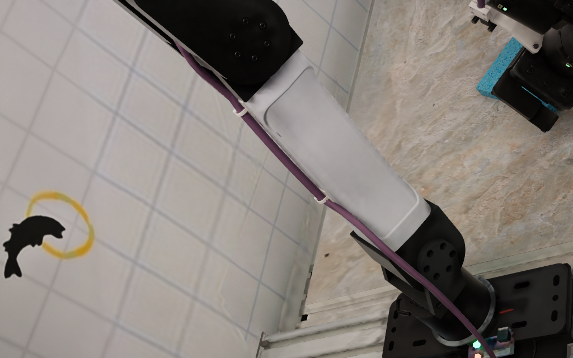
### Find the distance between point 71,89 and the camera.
About 101.6 centimetres.

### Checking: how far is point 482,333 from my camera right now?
Somewhere near 84.1 centimetres.

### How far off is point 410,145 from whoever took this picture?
111.8 centimetres, roughly.

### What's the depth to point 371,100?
I'd estimate 123.0 centimetres.

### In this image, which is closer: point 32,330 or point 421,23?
Point 32,330 sits closer.

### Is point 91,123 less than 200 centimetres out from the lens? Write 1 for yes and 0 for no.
1

